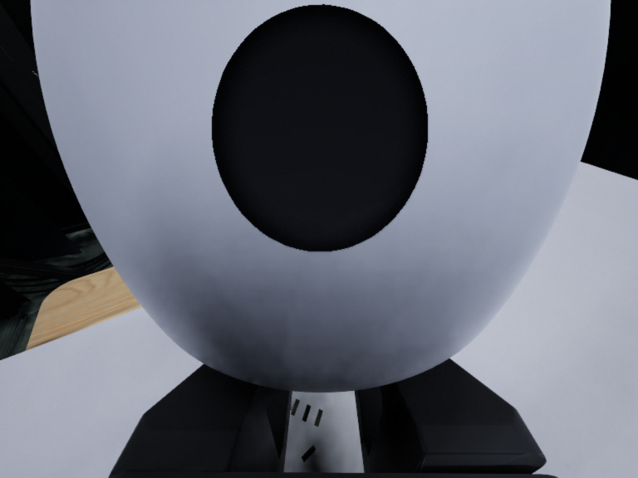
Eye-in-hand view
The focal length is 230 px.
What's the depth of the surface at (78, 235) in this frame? 1189 mm
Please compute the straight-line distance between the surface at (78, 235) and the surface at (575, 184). 1821 mm
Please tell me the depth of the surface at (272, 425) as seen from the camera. 82 mm
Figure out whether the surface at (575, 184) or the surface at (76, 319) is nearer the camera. the surface at (76, 319)
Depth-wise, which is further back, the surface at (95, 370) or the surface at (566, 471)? the surface at (95, 370)
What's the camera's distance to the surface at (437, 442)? 35 mm
